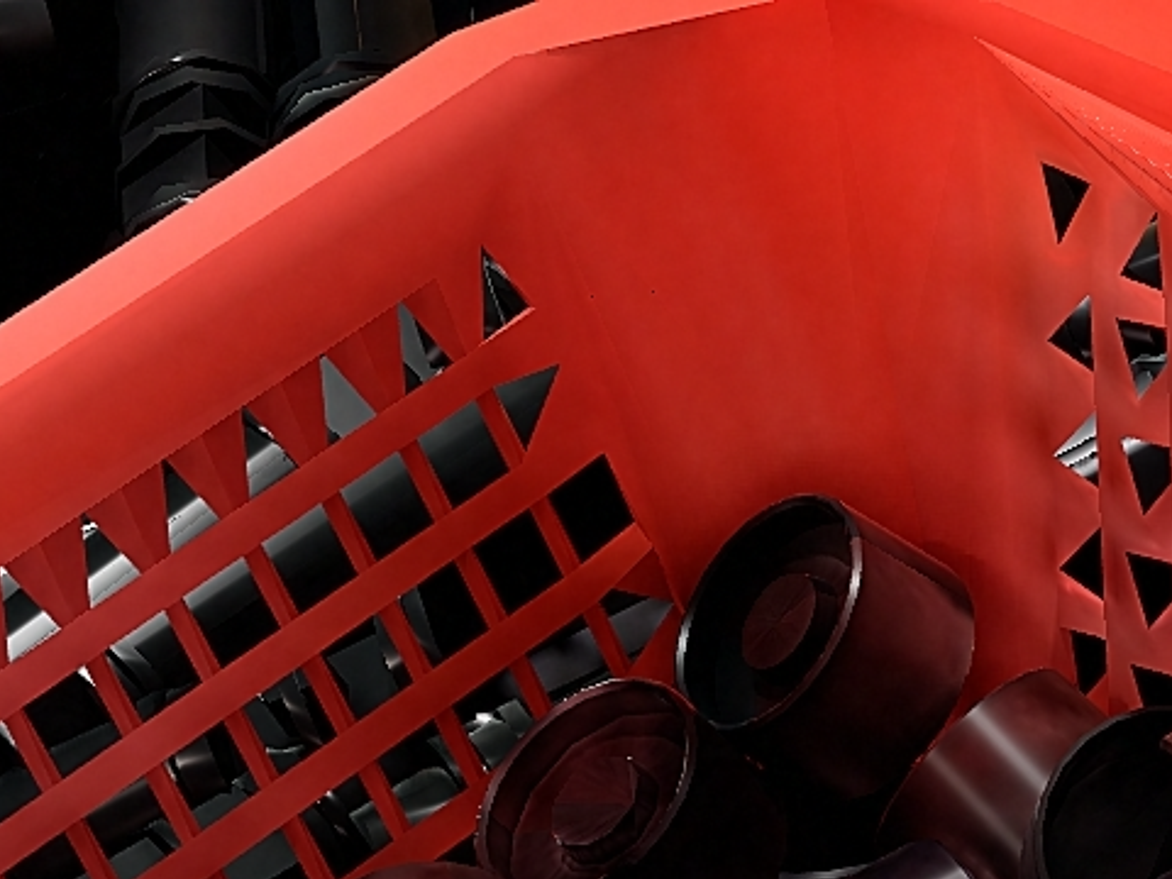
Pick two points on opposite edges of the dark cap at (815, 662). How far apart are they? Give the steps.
True span ~ 2.5 cm
Edge pixels: (756, 761), (893, 533)
Apparent span = sqrt((893 - 756)**2 + (761 - 533)**2) = 266 px
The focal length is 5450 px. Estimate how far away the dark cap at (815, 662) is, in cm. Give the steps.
Distance from the camera = focal length * true span / apparent span = 5450 * 2.5 / 266 = 51.2 cm
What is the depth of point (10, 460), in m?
0.484
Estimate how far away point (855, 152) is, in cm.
50.8
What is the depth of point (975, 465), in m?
0.517
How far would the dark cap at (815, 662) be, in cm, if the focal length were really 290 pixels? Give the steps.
Distance from the camera = focal length * true span / apparent span = 290 * 2.5 / 266 = 2.7 cm
